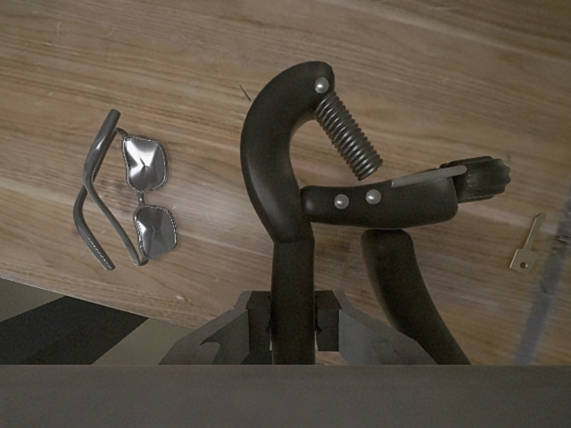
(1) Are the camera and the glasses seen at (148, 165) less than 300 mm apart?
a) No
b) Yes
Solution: b)
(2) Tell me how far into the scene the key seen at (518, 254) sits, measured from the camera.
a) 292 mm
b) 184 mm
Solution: b)
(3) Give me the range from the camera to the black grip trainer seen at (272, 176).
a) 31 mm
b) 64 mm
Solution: b)
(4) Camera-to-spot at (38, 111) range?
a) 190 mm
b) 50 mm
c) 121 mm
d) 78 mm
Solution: a)
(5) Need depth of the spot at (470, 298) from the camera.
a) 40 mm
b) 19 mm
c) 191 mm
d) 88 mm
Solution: c)
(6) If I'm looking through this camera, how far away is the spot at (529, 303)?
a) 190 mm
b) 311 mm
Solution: a)
